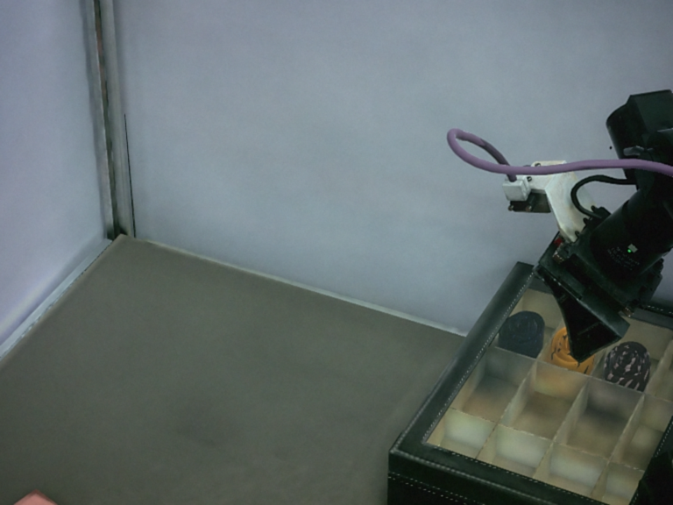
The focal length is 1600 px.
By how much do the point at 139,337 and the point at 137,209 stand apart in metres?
0.235

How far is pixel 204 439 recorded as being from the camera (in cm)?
162.7

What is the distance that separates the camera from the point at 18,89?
1.699m

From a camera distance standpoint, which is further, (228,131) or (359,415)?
(228,131)

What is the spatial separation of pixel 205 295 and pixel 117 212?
0.643 ft

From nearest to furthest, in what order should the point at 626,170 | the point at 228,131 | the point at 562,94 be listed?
1. the point at 626,170
2. the point at 562,94
3. the point at 228,131

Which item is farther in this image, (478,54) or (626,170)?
(478,54)

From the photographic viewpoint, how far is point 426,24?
5.308 ft

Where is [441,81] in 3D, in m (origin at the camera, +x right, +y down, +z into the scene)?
(0.108, -0.177, 1.649)

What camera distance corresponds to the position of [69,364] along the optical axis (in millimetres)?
1718

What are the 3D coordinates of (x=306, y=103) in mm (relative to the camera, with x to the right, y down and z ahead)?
(-33, -162, 1738)

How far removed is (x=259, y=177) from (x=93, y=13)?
0.261 m

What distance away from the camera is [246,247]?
1.897 meters

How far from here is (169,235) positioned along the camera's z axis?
6.360ft

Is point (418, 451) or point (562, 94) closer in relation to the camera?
point (418, 451)

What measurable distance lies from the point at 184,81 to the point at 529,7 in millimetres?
431

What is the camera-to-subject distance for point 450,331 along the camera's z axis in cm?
182.0

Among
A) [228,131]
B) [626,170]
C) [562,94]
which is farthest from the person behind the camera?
[228,131]

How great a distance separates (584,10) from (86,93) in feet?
1.992

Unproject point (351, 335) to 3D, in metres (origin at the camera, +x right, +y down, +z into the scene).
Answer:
(0.017, 0.091, 1.760)

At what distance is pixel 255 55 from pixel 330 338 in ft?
1.048

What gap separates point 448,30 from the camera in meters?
1.611

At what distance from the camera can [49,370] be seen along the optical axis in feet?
5.608
